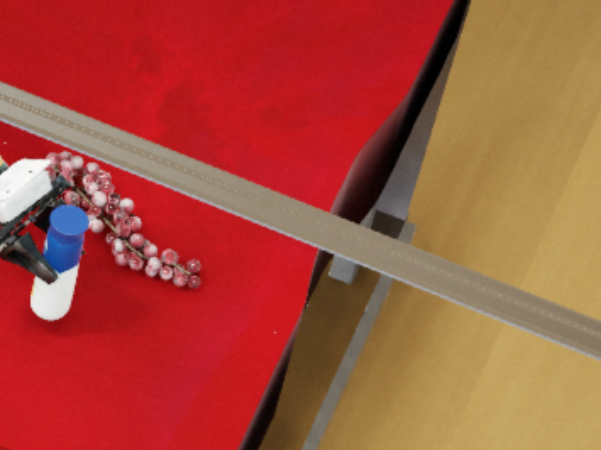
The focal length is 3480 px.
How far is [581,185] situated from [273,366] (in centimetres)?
145.7

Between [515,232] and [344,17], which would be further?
[515,232]

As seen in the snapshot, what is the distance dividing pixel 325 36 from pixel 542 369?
35.26 inches

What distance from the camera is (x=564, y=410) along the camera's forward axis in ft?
17.785

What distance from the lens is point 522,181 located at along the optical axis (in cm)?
572.6

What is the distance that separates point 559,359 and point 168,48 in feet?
3.473

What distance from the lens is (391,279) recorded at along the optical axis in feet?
17.939

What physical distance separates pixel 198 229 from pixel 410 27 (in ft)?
1.667

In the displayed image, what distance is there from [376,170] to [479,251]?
819mm

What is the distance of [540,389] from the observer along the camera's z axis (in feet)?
17.847

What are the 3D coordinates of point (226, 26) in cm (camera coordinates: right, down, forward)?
(-10.2, -27.3, 478.0)

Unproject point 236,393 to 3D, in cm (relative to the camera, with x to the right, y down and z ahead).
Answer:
(-8.1, 21.1, 435.9)

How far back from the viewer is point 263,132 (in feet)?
15.290

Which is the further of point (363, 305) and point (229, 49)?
point (363, 305)

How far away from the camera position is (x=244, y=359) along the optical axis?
439.7 cm

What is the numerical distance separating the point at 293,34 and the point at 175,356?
24.07 inches

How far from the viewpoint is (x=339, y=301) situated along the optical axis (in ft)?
17.996

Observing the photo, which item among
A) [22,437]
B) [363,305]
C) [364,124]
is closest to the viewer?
[22,437]

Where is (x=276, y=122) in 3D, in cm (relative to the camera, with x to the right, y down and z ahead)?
(-3.2, -13.8, 467.7)

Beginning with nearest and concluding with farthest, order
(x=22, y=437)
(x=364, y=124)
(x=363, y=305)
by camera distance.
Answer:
(x=22, y=437), (x=364, y=124), (x=363, y=305)

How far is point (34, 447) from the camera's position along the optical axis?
167.25 inches

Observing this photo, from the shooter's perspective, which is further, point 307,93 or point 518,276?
point 518,276

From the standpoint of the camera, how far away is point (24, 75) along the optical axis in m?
4.653
